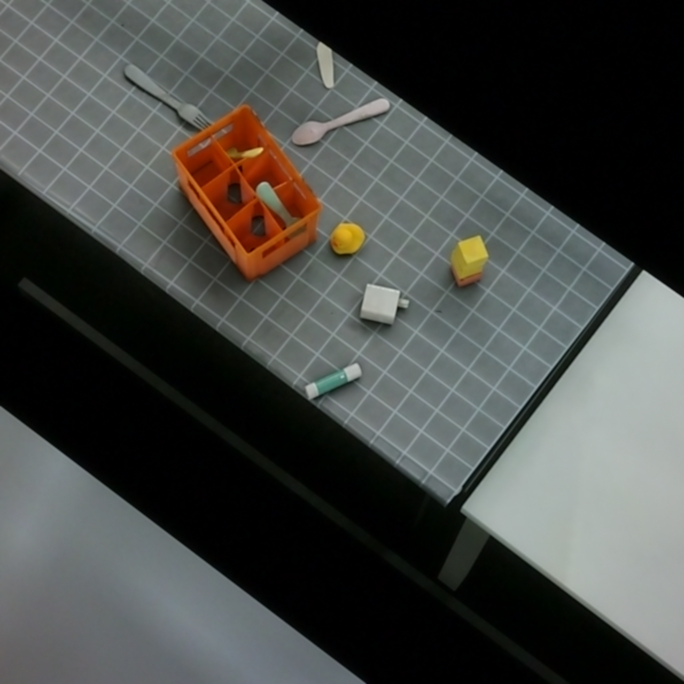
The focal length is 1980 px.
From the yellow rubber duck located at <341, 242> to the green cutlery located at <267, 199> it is 0.14 m.
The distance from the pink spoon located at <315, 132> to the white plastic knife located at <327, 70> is 0.11 m.
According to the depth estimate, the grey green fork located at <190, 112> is 2.99 m from the camera.
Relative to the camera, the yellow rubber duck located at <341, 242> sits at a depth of 2.92 m.
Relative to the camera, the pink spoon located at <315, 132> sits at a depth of 2.99 m.
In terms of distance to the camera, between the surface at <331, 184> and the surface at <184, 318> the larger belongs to the surface at <184, 318>.
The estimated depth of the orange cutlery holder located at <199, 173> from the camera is 2.98 m.
